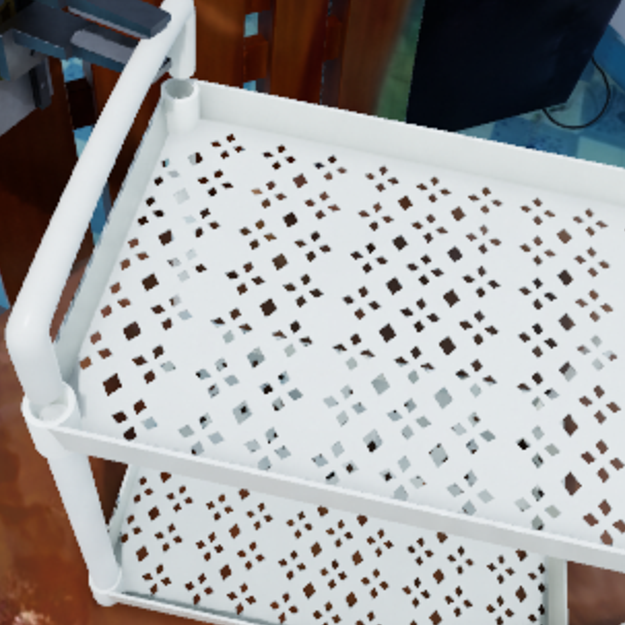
Input: Can you measure the white handle @ (19, 326) to the spot at pixel (217, 477)? Roughly is fine.
Output: 4 in
Input: Using depth, how far is the spot at pixel (450, 407) from the spot at pixel (104, 543)? Roughly is fine.
Output: 8 in
Input: I'd like the distance from the camera to the white handle @ (19, 326). Roughly is fine.
Output: 10 in
Input: How far away from the viewer does the spot at pixel (378, 388) sit? Roughly is fine.
Output: 25 in
Input: Let me know the depth of the spot at pixel (217, 477). Roughly is fine.
Output: 13 in
